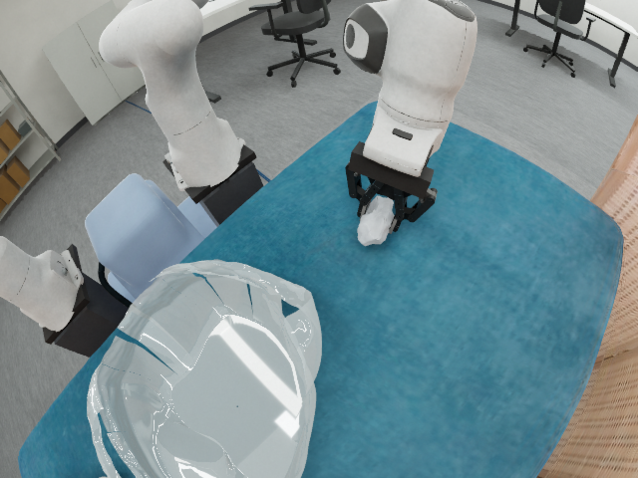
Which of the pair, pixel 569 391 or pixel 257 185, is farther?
pixel 257 185

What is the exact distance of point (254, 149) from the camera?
1.742 metres

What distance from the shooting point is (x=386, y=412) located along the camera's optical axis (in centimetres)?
34.3

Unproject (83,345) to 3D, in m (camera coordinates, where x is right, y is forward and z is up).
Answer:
(-0.570, 0.528, -0.257)

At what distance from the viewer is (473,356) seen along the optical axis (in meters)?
0.361

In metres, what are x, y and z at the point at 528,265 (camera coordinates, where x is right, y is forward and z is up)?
(0.353, 0.413, -0.044)

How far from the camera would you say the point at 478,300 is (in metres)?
0.402

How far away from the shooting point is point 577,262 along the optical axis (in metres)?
0.395

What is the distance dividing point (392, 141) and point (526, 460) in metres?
0.462

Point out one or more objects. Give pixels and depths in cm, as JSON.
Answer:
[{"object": "clear plastic container", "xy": [165, 416], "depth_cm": 35.8}, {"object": "crumpled wad", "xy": [376, 226], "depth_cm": 44.3}]

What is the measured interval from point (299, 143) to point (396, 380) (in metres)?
1.557

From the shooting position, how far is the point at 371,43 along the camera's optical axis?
0.267 meters

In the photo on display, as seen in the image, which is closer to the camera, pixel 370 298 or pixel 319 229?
pixel 370 298

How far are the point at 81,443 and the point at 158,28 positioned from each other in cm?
71.4

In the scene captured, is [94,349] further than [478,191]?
Yes

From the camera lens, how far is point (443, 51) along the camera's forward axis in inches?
8.58

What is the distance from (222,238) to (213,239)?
19 millimetres

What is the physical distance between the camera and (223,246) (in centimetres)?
52.4
